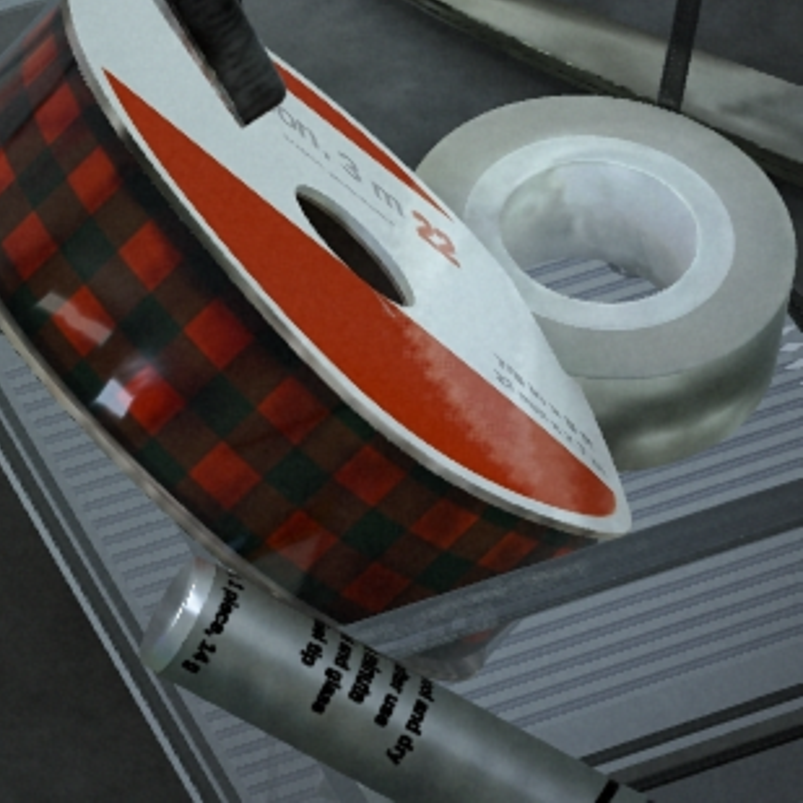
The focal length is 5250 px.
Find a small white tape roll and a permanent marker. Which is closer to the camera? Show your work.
Small white tape roll: at (718, 201), depth ≈ 71.1 cm
Permanent marker: at (424, 749), depth ≈ 58.9 cm
Compare the depths: 58.9 < 71.1
Closer: permanent marker
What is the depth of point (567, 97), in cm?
72.4
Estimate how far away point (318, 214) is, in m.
0.680
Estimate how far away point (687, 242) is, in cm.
71.2
